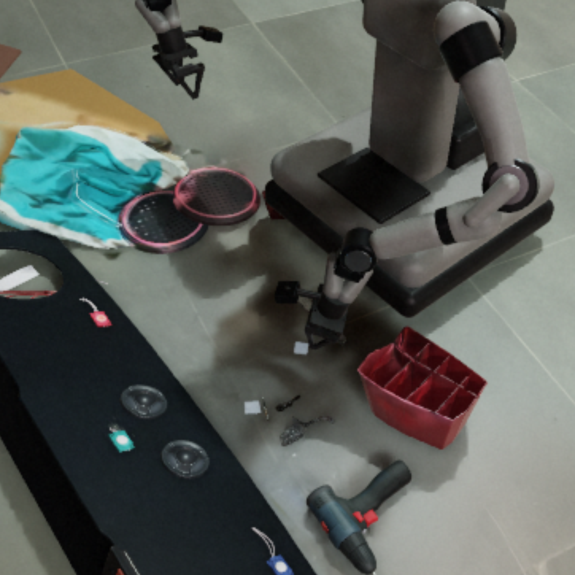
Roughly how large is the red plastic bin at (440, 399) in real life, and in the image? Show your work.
Real span ≈ 21.7 cm
Edge pixels: (367, 355), (466, 419)
Apparent span = √((466 − 367)² + (419 − 355)²) = 118 px
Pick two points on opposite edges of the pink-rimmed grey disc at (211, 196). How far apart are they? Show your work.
Real span ≈ 20.4 cm
Edge pixels: (173, 196), (260, 196)
Apparent span = 260 − 173 = 87 px
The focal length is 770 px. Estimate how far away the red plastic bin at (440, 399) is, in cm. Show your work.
Depth = focal length × real span ÷ apparent span = 770 × 21.7 ÷ 118 = 141.6 cm
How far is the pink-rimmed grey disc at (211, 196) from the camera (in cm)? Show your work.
Depth = focal length × real span ÷ apparent span = 770 × 20.4 ÷ 87 = 180.6 cm
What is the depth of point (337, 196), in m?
1.621
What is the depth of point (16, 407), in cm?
136.9
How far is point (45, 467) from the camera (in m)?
1.315
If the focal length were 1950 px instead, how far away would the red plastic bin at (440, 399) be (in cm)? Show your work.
Depth = focal length × real span ÷ apparent span = 1950 × 21.7 ÷ 118 = 358.6 cm
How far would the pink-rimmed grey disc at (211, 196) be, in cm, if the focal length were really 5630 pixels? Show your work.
Depth = focal length × real span ÷ apparent span = 5630 × 20.4 ÷ 87 = 1320.1 cm
